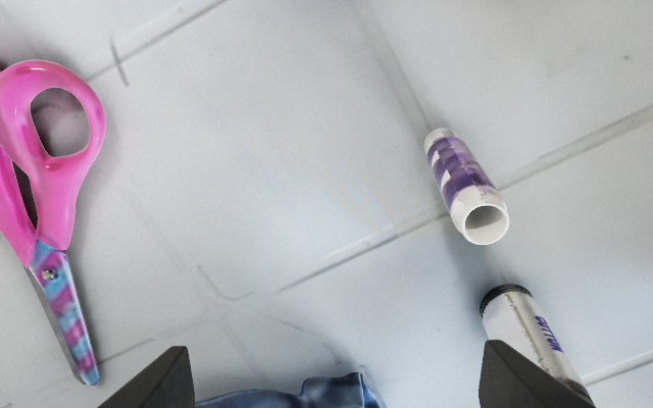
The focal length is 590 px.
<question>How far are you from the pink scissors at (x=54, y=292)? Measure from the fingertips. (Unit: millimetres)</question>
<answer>Approx. 134 mm</answer>
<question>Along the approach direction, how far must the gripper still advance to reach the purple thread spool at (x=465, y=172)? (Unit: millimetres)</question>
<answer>Approx. 51 mm</answer>
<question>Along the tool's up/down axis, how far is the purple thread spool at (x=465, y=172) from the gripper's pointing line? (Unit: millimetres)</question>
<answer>Up: 17 mm</answer>
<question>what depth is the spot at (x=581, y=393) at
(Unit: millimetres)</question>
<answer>Approx. 161 mm</answer>
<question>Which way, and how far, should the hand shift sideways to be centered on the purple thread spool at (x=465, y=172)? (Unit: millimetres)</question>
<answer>Right: 34 mm</answer>
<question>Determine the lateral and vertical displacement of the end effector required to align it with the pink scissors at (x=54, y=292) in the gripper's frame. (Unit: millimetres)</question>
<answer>Left: 96 mm, down: 43 mm</answer>
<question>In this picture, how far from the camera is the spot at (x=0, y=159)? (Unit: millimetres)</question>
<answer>Approx. 181 mm</answer>
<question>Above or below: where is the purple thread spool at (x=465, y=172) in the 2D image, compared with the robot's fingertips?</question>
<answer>Above</answer>
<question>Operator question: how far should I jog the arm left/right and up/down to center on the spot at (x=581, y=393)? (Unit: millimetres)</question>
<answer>Right: 67 mm, down: 40 mm</answer>
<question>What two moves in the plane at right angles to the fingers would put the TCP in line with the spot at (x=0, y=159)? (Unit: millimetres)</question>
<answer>Left: 101 mm, up: 8 mm</answer>
